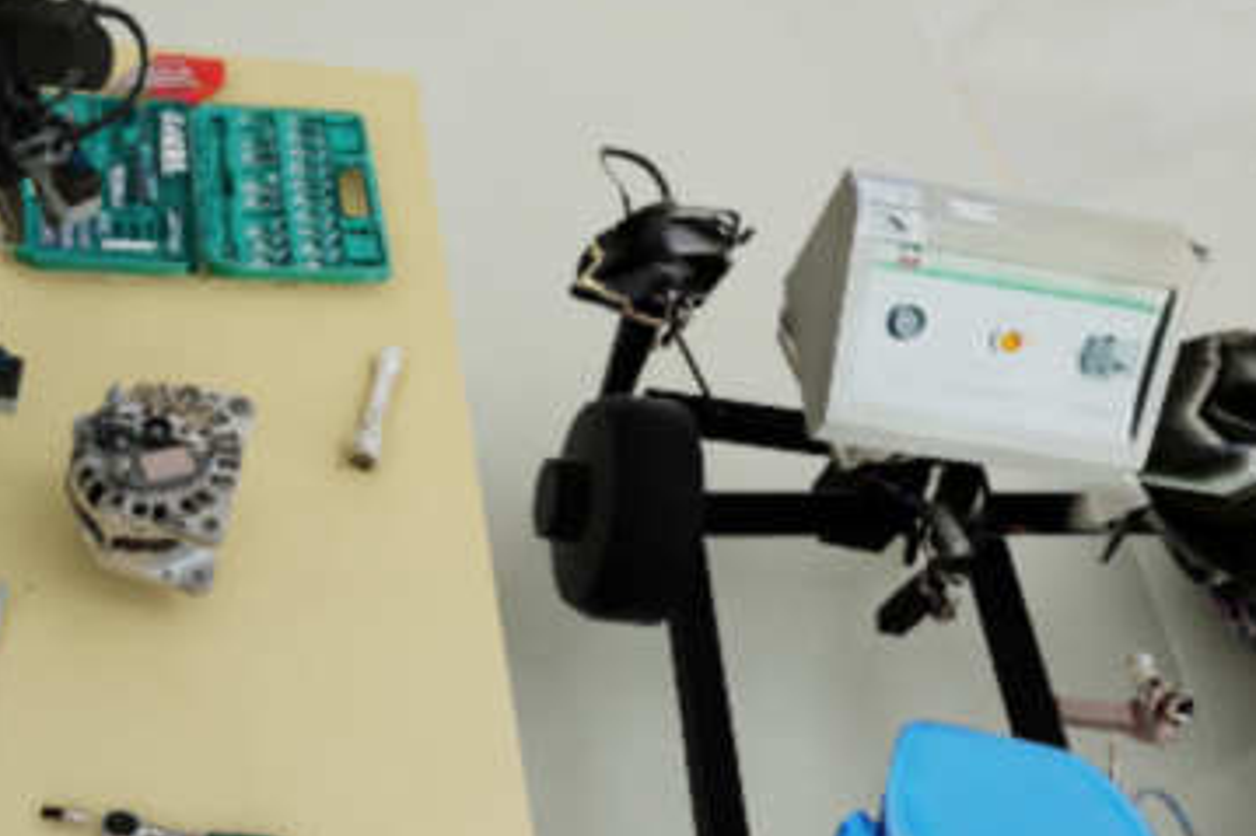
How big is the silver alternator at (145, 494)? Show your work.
Real size ≈ 16.1 cm
Edges: (126, 573), (172, 388)
Apparent size = √((172 − 126)² + (573 − 388)²) = 191 px
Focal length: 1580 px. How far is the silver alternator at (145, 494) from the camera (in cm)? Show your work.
Distance = focal length × real size ÷ apparent size = 1580 × 16.1 ÷ 191 = 133.2 cm
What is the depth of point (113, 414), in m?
1.316
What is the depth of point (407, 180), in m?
1.820
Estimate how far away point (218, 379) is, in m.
1.568
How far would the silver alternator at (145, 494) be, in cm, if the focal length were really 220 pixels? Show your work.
Distance = focal length × real size ÷ apparent size = 220 × 16.1 ÷ 191 = 18.5 cm
